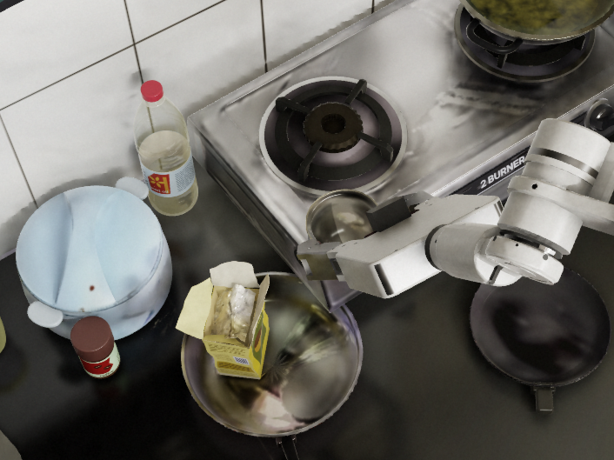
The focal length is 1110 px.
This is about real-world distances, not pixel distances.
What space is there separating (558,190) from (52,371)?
896 millimetres

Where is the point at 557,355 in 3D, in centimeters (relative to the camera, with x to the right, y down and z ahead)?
(35.2, 17.6, 155.9)

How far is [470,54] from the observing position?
1.67m

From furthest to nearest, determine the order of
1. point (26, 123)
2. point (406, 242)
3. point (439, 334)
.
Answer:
point (439, 334) → point (26, 123) → point (406, 242)

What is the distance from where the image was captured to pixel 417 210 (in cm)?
122.1

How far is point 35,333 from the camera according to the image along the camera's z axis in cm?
159.7

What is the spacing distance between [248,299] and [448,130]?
38.9 centimetres

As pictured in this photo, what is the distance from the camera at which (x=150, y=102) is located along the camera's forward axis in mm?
1489

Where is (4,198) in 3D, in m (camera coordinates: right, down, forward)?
(-0.425, -0.044, 1.567)

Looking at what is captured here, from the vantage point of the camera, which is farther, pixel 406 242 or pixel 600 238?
pixel 600 238

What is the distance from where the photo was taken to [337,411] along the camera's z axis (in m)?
1.53

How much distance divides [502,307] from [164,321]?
0.49 metres

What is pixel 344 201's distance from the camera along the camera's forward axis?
141.0 cm

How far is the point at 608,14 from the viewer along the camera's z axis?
5.218ft

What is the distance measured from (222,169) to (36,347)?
0.37m

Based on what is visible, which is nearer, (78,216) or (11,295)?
(78,216)

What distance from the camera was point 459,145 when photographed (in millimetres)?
1588
